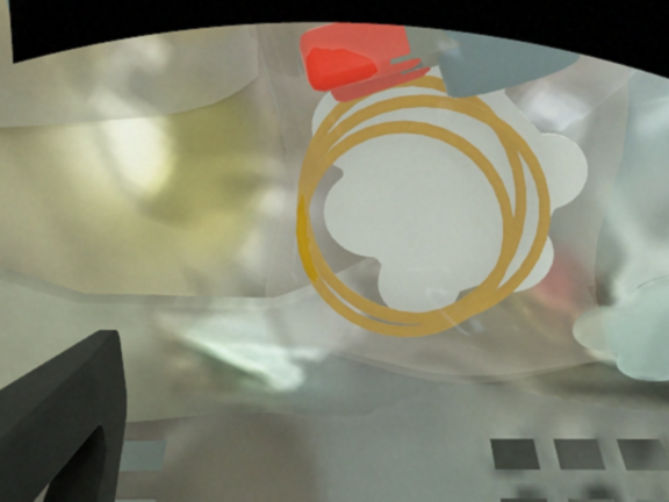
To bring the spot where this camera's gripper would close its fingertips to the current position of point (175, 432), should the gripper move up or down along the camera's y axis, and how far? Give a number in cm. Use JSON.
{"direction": "down", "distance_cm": 2.2}

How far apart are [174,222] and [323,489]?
2.38 inches

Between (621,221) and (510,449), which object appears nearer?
(621,221)

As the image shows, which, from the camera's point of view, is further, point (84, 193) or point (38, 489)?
point (84, 193)

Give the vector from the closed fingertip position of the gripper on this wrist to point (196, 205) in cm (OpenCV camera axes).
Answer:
(-3.9, -2.4, 3.3)

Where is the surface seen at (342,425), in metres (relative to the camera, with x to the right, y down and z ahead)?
(0.002, 0.037, 0.201)

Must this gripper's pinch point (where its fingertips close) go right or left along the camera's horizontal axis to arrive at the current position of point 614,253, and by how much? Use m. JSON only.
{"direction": "right", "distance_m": 0.036}

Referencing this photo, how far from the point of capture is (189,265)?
0.182 metres

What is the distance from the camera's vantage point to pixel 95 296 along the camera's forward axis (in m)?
0.187

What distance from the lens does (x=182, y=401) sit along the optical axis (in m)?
0.201

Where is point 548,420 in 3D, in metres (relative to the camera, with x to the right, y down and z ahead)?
(0.045, 0.036, 0.202)

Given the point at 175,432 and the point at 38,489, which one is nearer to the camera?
the point at 38,489

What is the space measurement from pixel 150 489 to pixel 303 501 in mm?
31

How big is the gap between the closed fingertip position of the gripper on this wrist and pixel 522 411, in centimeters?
7.3

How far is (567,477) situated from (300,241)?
2.86 inches

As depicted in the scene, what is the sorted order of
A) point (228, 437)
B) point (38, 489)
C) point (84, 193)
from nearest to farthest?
1. point (38, 489)
2. point (84, 193)
3. point (228, 437)

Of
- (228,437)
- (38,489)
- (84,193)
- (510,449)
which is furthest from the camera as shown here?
(510,449)

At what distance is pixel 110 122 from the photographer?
164 mm

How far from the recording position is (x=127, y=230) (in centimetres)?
17.4

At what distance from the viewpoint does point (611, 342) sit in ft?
0.592

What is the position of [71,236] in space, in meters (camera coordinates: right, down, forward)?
(-0.050, -0.003, 0.180)

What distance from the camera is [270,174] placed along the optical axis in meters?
0.173

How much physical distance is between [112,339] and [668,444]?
12.1 cm

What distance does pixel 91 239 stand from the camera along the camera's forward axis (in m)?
0.179

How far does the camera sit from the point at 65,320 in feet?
0.613

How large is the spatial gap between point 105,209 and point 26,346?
39 mm
